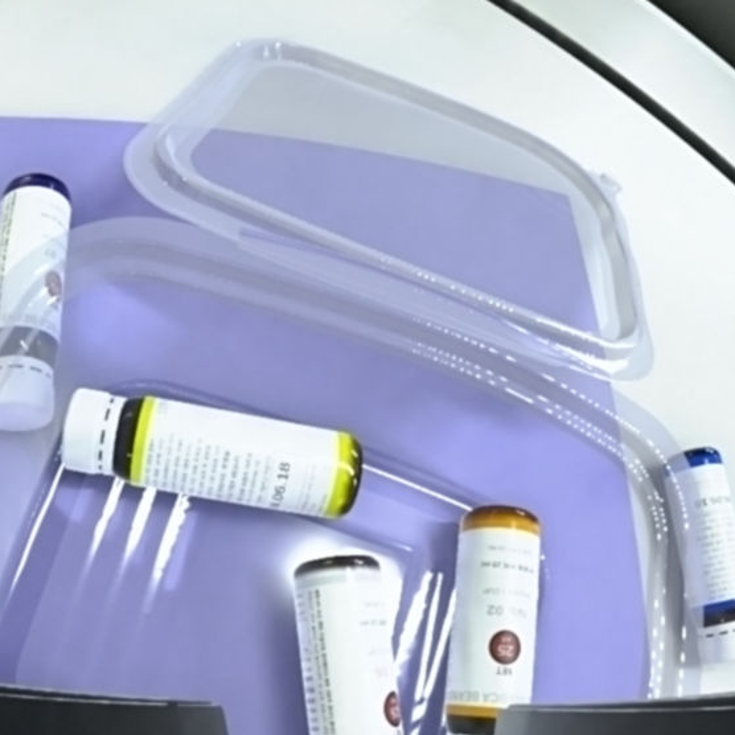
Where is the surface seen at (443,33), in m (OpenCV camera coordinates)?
(0.038, -0.178, 0.325)

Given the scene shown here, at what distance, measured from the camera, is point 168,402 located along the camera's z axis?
0.169 m

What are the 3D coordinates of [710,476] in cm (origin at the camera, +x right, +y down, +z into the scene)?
(12.4, 3.7, 21.7)

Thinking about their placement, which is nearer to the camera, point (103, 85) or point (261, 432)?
point (261, 432)

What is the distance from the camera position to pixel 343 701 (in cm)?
14.6

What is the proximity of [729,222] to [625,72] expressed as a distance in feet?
0.381

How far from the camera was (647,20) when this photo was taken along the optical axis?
0.424 meters

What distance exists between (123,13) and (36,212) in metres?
0.144

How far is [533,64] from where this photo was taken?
0.338 meters

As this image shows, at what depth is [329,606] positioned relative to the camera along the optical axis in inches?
6.13

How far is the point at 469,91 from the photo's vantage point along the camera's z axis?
1.005ft

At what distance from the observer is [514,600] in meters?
0.169

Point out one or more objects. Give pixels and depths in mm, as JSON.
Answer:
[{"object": "white bottle", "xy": [487, 673], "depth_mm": 159}]

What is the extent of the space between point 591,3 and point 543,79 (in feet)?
0.444

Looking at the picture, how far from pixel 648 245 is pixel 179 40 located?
9.21 inches

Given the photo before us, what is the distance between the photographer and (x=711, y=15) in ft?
1.437
